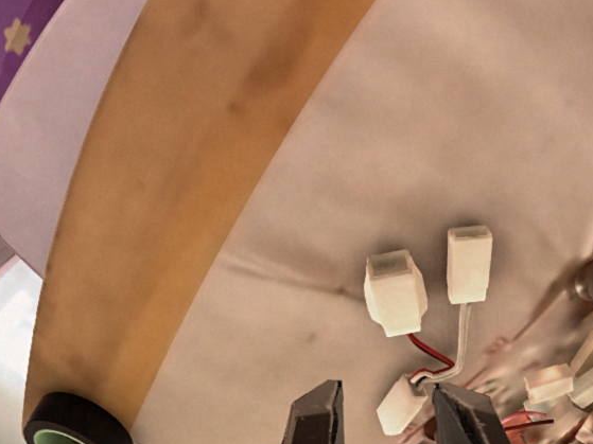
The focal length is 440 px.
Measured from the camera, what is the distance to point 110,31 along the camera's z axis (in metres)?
0.131

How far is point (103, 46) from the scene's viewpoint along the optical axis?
0.435 feet

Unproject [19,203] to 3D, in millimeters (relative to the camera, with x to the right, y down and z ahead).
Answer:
(-115, -9, 160)

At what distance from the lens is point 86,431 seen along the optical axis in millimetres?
160

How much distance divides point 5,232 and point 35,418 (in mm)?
81

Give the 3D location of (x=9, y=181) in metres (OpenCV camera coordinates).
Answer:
(-0.119, -0.018, 0.156)

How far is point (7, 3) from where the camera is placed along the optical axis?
0.437m

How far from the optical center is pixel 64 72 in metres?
0.137

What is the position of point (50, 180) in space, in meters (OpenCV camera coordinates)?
(-0.096, -0.017, 0.155)

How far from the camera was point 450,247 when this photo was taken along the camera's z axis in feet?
0.400

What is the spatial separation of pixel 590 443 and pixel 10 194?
22.4 cm

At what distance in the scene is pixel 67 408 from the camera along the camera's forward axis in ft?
0.543

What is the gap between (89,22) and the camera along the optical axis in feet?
0.425

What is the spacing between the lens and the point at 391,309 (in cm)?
12.4
